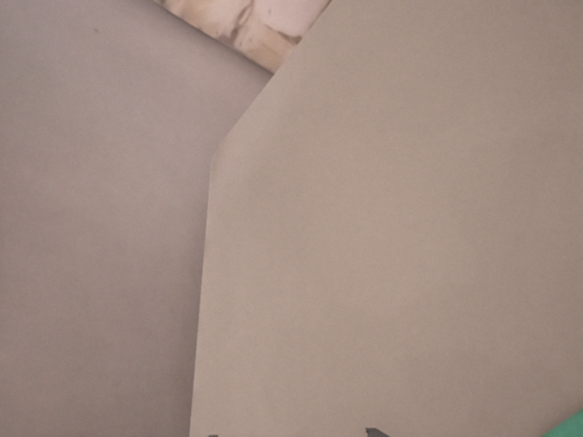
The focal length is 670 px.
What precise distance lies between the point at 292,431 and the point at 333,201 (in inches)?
3.42

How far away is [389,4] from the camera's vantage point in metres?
0.294

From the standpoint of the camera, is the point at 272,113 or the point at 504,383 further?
the point at 272,113

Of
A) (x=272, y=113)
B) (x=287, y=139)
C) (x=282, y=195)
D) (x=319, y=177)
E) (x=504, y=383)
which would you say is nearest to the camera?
(x=504, y=383)

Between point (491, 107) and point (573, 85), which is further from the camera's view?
point (491, 107)

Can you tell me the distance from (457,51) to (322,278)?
0.089 meters

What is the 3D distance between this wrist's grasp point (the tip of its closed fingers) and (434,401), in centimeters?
5.1

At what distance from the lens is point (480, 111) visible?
0.196m

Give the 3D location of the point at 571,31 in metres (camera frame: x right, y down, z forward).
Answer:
(0.075, -0.050, 0.179)

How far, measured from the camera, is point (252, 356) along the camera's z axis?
243 mm

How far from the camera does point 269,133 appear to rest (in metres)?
0.348

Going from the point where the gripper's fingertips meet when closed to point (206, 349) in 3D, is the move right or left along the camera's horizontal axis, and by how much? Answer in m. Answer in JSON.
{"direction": "left", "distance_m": 0.036}

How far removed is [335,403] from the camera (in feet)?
0.616

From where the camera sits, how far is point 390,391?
17.1 cm

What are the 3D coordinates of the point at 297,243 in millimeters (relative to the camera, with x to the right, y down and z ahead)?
(2, 10, 257)

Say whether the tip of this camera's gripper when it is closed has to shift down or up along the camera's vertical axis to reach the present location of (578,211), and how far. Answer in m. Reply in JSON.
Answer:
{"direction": "up", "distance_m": 0.047}

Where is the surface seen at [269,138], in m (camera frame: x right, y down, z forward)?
(-0.012, -0.041, 0.344)

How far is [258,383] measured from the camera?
0.230m

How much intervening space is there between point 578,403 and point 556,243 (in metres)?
0.038

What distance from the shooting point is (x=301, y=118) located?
0.318 meters

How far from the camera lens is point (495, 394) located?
142 millimetres

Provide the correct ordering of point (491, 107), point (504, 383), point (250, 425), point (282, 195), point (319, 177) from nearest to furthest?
point (504, 383)
point (491, 107)
point (250, 425)
point (319, 177)
point (282, 195)

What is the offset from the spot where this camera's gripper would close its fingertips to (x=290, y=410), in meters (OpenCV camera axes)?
(-0.001, 0.014, 0.088)

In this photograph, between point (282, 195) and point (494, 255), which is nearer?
point (494, 255)

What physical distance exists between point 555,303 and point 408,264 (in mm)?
55

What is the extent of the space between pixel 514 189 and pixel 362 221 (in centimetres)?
6.5

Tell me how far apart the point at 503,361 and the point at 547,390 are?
14 millimetres
